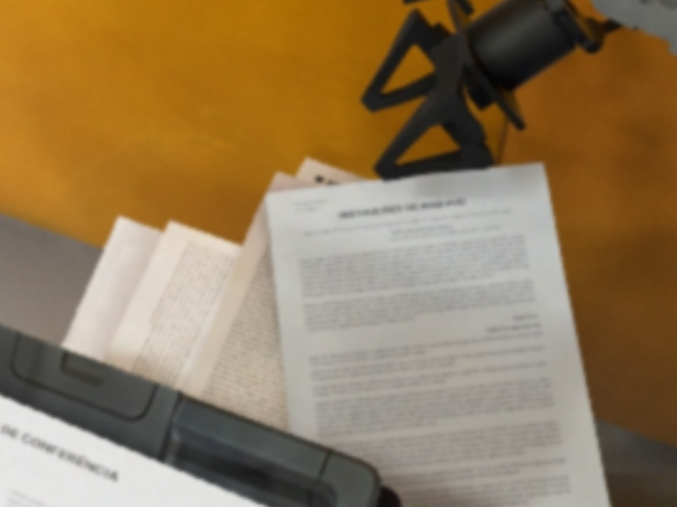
[request] Estimate how far from the lens the spot at column 21, row 429 is. Reply in plain English.
[reply] Its depth is about 64.1 cm.
[request] Could you tell me how far apart the spot at column 229, row 373 and the spot at column 277, row 503 really are? Reply in plain English.
[reply] Estimated: 24.8 cm.
[request] How far away does the spot at column 490, row 36 sit from the point where this was shot? Reply in plain English.
[reply] 89.1 cm, roughly.
[request] Work out which of the spot at column 277, row 503 and the spot at column 483, row 457 is closer to the camera. Reply in plain English.
[reply] The spot at column 277, row 503, I think.
